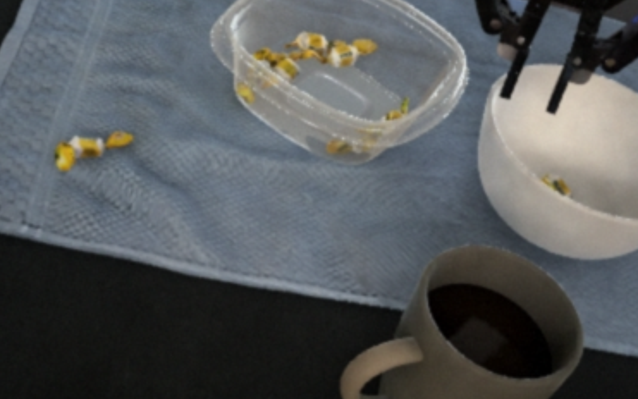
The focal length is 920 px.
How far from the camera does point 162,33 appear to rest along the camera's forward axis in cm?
72.2

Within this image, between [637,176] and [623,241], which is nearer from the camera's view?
[623,241]

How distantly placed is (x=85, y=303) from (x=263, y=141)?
0.638 ft

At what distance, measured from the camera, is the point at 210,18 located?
75.3 cm

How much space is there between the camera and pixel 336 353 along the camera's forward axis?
56.2cm

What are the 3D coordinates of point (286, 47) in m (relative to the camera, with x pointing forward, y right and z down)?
(0.740, -0.026, -0.122)

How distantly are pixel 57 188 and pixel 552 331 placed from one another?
1.039 ft

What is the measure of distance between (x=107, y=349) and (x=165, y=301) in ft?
0.163

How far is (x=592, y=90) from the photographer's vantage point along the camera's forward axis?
0.706 metres

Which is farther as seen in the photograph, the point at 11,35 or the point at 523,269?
the point at 11,35

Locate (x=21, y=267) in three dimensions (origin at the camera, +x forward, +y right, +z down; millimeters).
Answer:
(546, -177, 40)

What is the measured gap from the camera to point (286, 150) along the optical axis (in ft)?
2.200

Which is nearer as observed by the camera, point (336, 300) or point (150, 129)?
point (336, 300)

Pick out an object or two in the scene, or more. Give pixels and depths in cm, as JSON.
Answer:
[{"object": "grey mug", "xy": [449, 375], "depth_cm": 45.3}]

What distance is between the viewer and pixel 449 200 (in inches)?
26.67

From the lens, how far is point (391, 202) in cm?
66.1

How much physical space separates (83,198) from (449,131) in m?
0.299

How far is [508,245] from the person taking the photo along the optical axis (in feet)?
2.152
